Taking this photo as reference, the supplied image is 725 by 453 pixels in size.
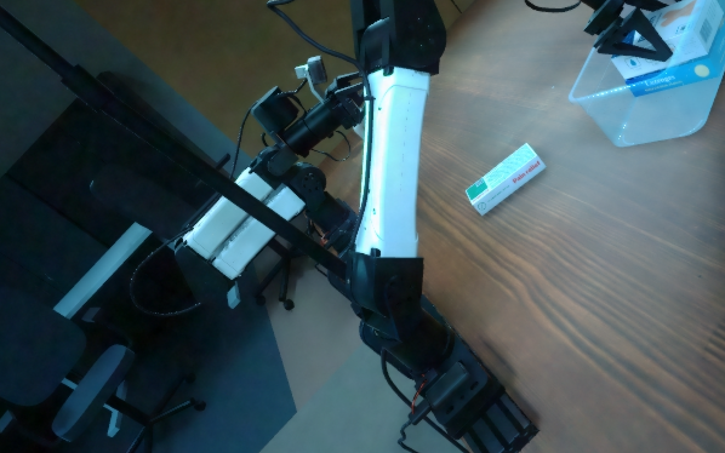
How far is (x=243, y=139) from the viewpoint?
4.951 feet

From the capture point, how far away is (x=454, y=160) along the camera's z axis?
1.02 m

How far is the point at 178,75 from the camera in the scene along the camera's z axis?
4.611 feet

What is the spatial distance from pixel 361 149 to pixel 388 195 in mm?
859

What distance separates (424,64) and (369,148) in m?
0.10

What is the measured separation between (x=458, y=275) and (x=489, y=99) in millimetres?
453

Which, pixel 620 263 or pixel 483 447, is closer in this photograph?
pixel 483 447

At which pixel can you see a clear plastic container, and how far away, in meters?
(620, 105), 0.648 meters

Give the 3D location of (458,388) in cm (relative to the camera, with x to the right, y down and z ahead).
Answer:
(9.9, 16.6, 57.3)

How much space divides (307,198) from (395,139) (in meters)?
0.47

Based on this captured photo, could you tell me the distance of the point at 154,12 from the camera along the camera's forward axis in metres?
1.34

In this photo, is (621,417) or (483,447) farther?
(483,447)

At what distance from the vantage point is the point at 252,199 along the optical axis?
77.7 cm

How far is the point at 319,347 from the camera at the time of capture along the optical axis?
2.45m

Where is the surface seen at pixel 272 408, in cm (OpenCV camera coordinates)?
(-38.4, 77.7, 239.5)

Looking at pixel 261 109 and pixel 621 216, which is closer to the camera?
pixel 621 216

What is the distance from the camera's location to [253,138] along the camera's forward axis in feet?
4.98

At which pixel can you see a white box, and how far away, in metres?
(508, 179), 0.811 metres

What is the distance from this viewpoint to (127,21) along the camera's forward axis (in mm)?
1330
